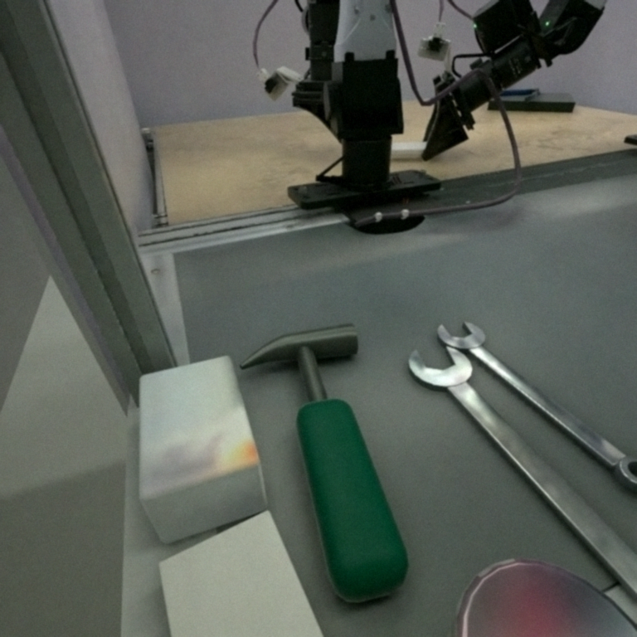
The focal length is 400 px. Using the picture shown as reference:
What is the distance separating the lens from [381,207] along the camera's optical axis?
51.5cm

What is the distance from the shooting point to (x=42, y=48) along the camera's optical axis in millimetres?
152

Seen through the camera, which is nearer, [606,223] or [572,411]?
[572,411]

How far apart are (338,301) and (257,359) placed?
4.39 inches

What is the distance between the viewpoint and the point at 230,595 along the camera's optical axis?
0.496ft

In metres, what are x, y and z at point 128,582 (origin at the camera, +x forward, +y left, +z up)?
(0.179, 0.085, -0.118)

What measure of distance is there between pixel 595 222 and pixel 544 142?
1.384ft

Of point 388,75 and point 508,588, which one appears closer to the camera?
point 508,588

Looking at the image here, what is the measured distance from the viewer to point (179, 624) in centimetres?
14.4

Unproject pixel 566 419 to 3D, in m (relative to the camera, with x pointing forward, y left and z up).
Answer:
(0.235, -0.146, -0.059)

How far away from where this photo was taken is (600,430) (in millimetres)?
234

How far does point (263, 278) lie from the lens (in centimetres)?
39.3

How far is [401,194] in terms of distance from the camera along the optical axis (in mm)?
519

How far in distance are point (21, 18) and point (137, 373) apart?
176 millimetres

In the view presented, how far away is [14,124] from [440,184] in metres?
0.480

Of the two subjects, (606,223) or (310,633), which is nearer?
(310,633)

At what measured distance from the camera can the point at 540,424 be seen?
0.240 meters
